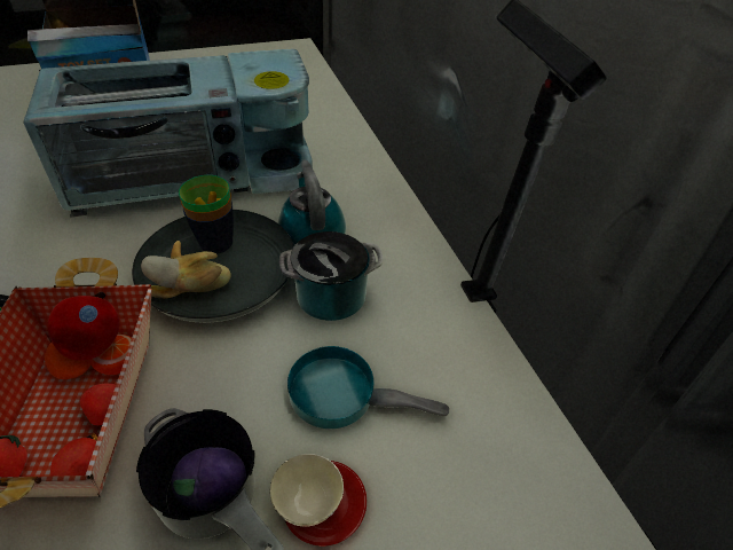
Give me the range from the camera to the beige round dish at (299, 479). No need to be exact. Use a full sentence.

The image puts the beige round dish at (299, 479) at a depth of 61 cm.

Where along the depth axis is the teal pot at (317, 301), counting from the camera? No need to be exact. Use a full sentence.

The camera is separated from the teal pot at (317, 301) by 77 cm.

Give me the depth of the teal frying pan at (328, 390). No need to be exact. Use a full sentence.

Relative to the camera, the teal frying pan at (328, 390) sits at a depth of 71 cm.

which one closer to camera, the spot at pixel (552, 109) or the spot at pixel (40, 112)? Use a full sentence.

Comparing the spot at pixel (552, 109) with the spot at pixel (40, 112), the nearer to the camera is the spot at pixel (552, 109).

